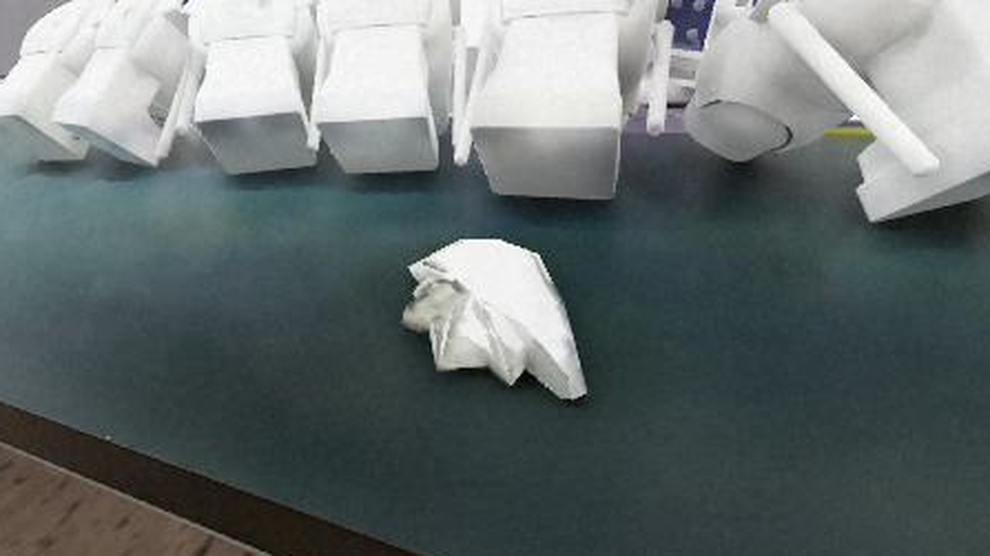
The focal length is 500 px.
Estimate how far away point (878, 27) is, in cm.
22.5
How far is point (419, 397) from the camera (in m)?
0.162
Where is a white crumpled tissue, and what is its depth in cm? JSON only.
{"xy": [466, 297], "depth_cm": 18.8}
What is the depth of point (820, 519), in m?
0.115
